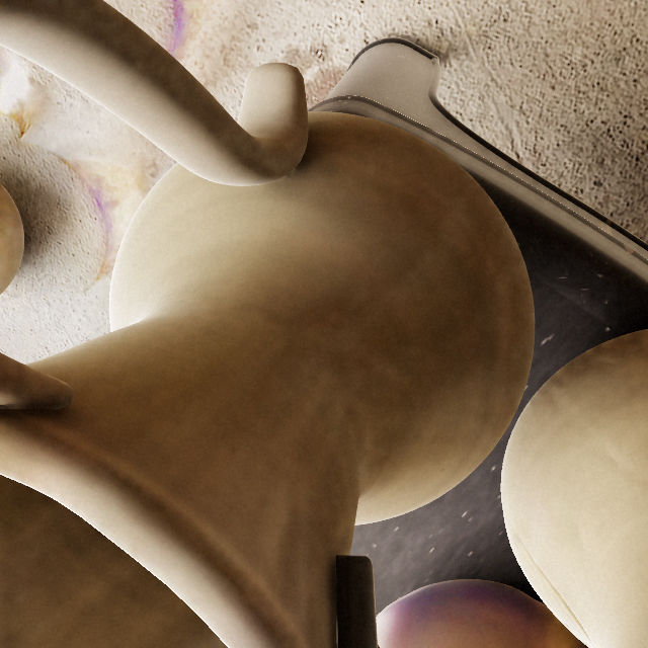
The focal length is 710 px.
the surface at (631, 519) distance from lens (metres) = 0.26
the surface at (81, 165) distance from viewpoint (metres) = 0.73
the surface at (108, 642) range from camera (metres) = 0.18
larger camera distance the surface at (43, 123) or the surface at (310, 181) = surface at (43, 123)
